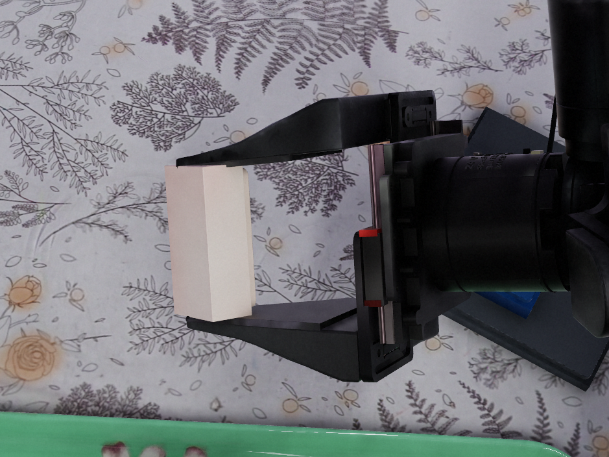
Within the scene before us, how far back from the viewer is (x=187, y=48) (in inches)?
32.42

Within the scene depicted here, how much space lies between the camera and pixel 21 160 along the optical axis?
2.593 ft

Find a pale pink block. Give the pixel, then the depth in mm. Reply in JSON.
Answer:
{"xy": [224, 233], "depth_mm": 547}

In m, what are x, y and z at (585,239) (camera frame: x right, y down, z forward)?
(0.097, 0.004, 0.459)

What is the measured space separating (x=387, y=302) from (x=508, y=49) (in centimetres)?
34.3

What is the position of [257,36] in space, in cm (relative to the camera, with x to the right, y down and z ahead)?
(-2.9, -11.9, 82.8)

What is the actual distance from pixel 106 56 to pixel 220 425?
0.820 ft

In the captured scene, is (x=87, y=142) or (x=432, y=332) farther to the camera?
(x=87, y=142)

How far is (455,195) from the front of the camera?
1.758 ft

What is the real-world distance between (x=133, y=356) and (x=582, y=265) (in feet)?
1.146

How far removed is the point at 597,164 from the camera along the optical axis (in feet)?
1.711

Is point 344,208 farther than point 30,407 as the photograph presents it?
Yes

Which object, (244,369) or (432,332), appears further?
(244,369)

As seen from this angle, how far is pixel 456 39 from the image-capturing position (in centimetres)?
83.2

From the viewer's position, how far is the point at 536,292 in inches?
29.00

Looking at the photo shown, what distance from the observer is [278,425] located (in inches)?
28.85

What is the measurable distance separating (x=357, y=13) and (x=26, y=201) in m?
0.237

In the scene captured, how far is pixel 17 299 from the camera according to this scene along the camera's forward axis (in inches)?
29.78
